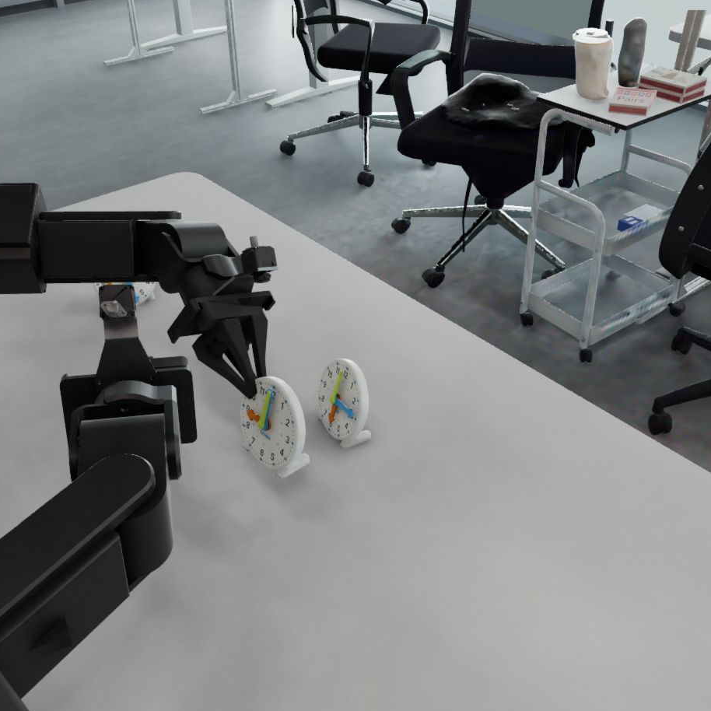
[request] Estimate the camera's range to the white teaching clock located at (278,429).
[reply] 33.5 in
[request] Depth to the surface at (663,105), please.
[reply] 83.3 in
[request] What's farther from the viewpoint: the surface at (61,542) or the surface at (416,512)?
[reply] The surface at (416,512)
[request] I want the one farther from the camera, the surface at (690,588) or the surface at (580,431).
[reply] The surface at (580,431)
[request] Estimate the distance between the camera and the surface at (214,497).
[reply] 36.5 in
